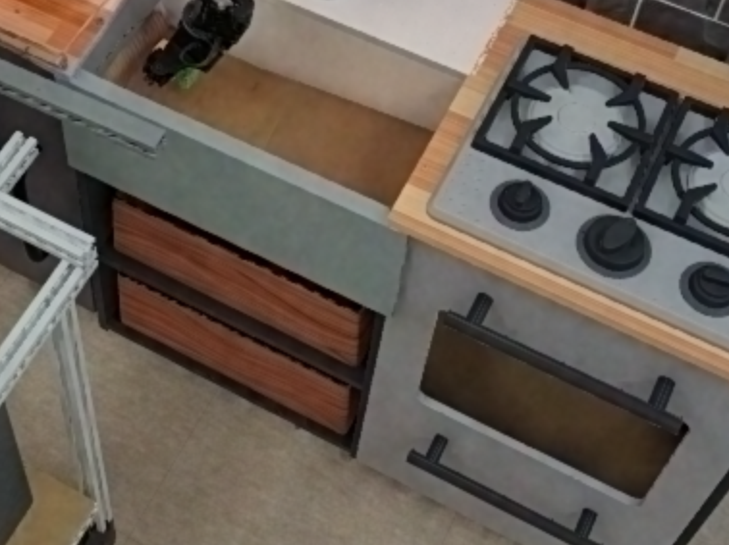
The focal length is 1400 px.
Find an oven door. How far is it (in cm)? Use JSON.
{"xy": [473, 393], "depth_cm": 131.3}
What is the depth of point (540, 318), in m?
1.143
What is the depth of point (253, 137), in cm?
132.6
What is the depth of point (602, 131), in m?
1.165
